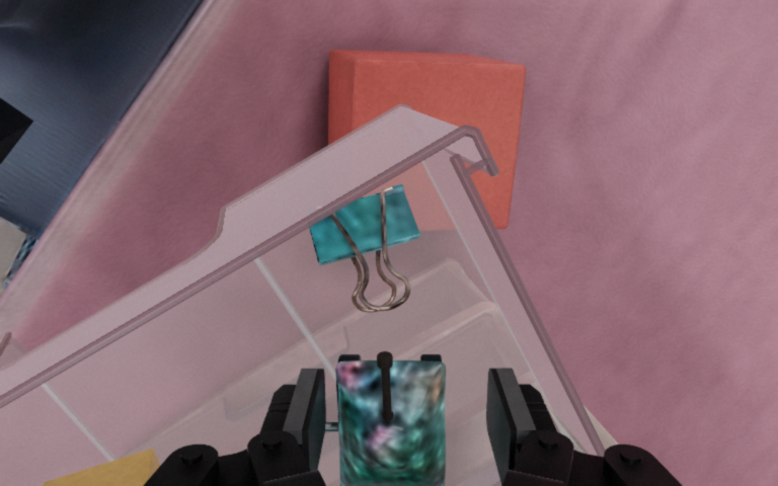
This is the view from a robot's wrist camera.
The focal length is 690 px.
Q1. What lateral offset do the fingertips have to make up to be aligned with the teal binder clip located at <357, 221>?
A1. 15 mm left

Q2. How much more forward travel do the fingers need to be level with the teal binder clip located at <357, 221>?
A2. 13 mm

Q3. I need to center on the spot at <461, 79>. Shift left or right?
A3. right

Q4. How much more forward travel do the fingers need to be level with the spot at <428, 60>?
A4. 100 mm

Q5. Give the two-axis move, ignoring depth, that centers the gripper on the spot at <332, 235>.
A5. 22 mm left / 50 mm up

